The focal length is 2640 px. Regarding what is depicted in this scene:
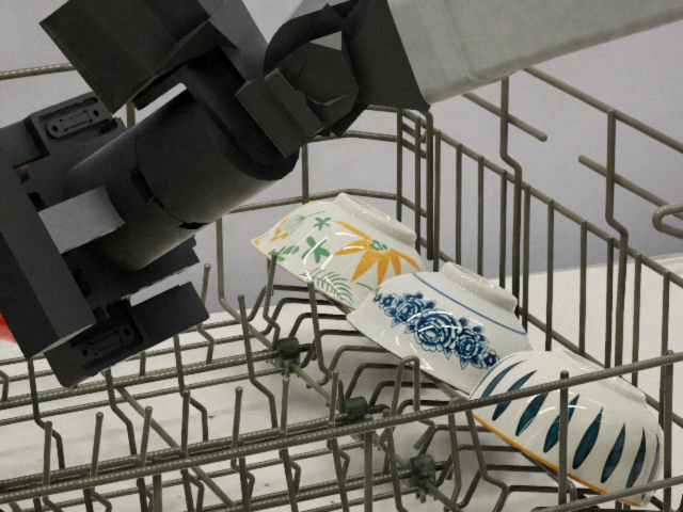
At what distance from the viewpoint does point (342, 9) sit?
112.2 cm

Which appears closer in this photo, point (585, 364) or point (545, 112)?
point (585, 364)

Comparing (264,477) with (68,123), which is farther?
(264,477)

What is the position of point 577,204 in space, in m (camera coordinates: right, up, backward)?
(0.170, 0.037, -1.902)

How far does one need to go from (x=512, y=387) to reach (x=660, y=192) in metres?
0.554

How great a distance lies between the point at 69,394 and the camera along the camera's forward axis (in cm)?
157.4

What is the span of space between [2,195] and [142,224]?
0.072 m

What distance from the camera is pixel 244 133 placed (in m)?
1.158

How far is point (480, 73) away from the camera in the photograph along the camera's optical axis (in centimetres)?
111.8

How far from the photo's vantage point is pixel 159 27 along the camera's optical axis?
1149 millimetres

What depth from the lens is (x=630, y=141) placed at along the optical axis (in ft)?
6.228

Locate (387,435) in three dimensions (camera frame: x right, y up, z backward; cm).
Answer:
(2.4, -9.3, -136.4)

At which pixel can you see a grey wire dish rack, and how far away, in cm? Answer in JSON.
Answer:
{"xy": [419, 467], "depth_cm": 146.8}

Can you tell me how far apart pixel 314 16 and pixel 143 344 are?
0.667ft

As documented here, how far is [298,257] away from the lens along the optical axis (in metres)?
1.612

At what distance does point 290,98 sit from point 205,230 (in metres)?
0.692

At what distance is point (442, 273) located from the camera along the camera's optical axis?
5.046 feet
